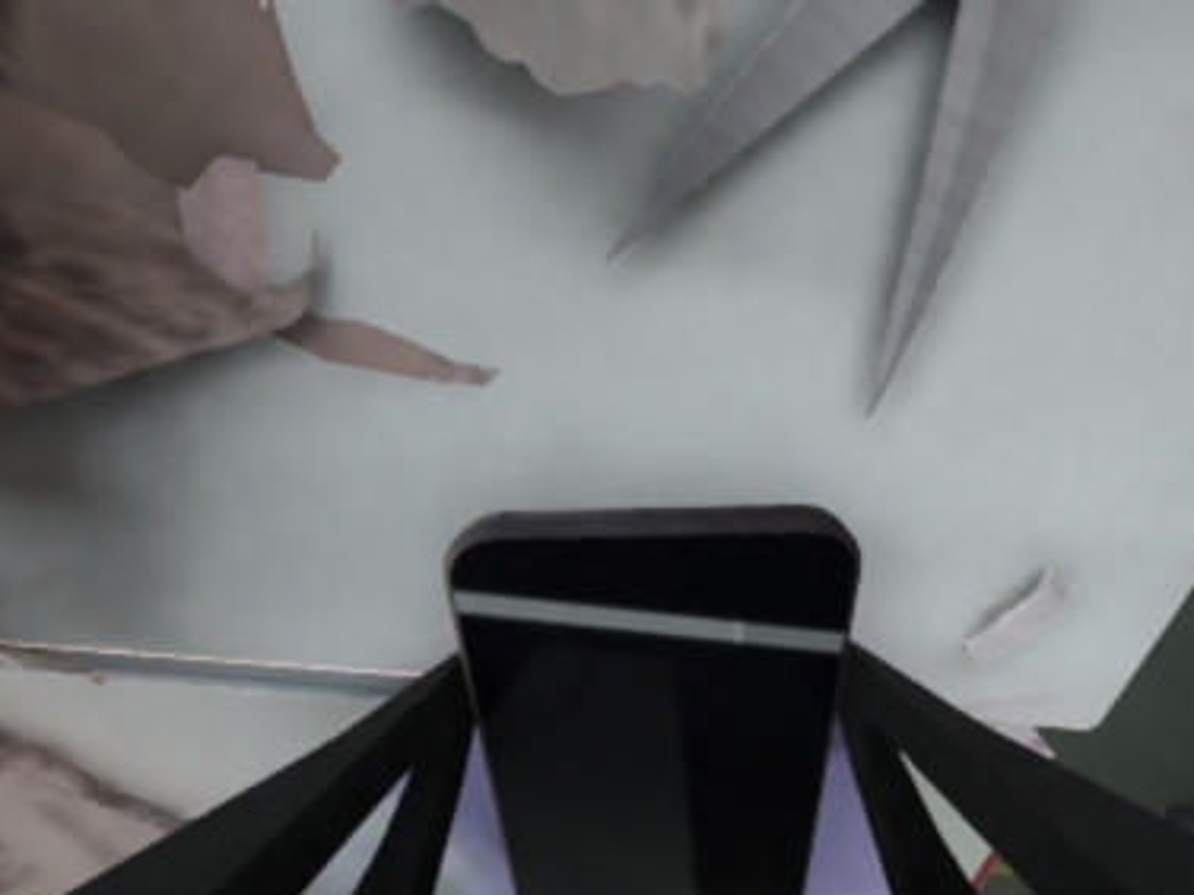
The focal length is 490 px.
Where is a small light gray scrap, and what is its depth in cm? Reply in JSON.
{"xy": [1043, 601], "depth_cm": 12.2}
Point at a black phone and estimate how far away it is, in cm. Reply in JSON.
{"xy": [627, 887], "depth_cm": 12.7}
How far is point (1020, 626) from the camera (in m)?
0.124
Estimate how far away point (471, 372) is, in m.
0.101
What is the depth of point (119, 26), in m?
0.072
